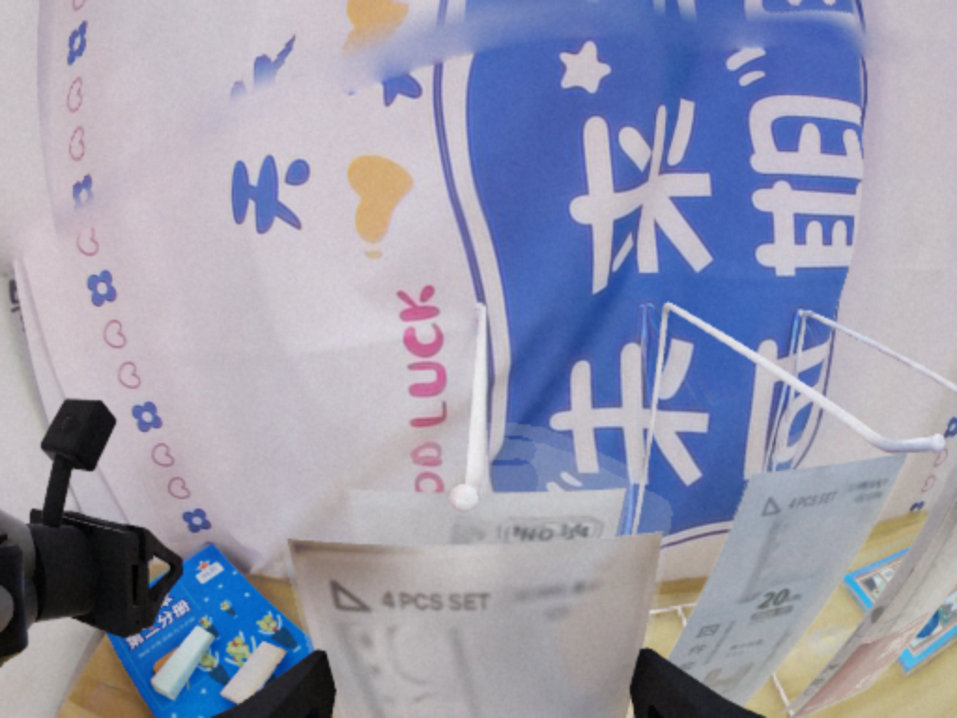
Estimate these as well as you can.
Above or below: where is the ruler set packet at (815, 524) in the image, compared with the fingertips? The ruler set packet at (815, 524) appears above the fingertips in the image.
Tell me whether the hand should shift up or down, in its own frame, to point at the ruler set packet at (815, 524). It's up.
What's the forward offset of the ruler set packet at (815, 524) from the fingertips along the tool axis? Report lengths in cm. About 3.7 centimeters along the axis.
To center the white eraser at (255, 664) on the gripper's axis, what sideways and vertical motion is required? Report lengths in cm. Move 18.1 centimeters left and 20.0 centimeters down.
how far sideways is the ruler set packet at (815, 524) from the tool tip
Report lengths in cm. Just about 12.0 centimeters right.
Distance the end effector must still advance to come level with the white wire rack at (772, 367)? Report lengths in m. Still 0.080 meters.
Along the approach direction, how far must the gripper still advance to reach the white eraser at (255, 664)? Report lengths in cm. The white eraser at (255, 664) is 15.8 centimeters ahead.
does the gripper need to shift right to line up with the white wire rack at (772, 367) yep
